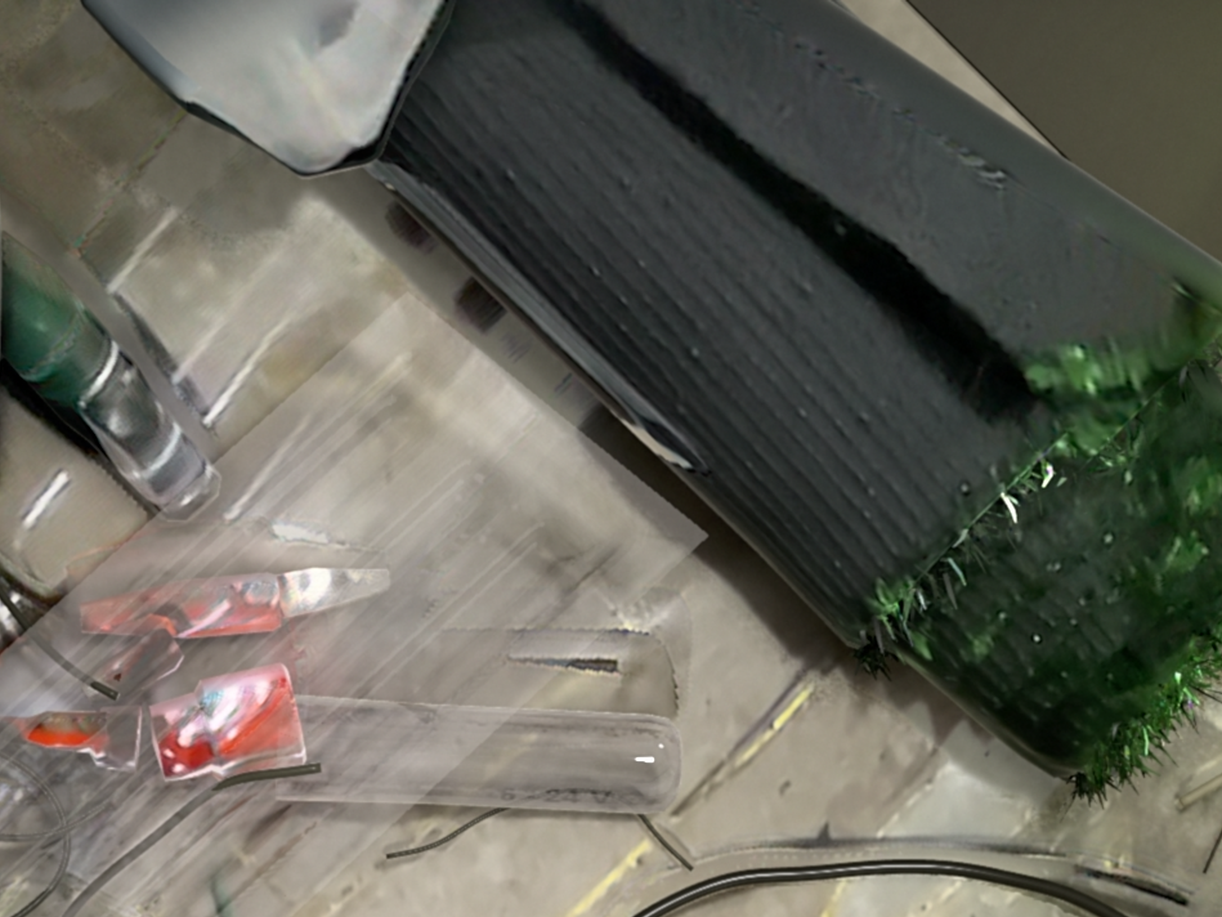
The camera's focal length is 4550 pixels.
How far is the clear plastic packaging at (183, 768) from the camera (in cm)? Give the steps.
Actual span ~ 9.0 cm
Edge pixels: (41, 617), (308, 900)
Apparent span = sqrt((308 - 41)**2 + (900 - 617)**2) = 389 px
Depth = focal length * actual span / apparent span = 4550 * 9.0 / 389 = 105.3 cm
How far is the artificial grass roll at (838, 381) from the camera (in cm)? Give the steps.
Actual span ~ 11.3 cm
Edge pixels: (739, 534), (1010, 121)
Apparent span = sqrt((1010 - 739)**2 + (534 - 121)**2) = 494 px
Depth = focal length * actual span / apparent span = 4550 * 11.3 / 494 = 104.1 cm
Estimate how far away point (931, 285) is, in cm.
102.4
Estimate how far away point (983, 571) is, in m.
1.029
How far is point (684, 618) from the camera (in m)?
1.092
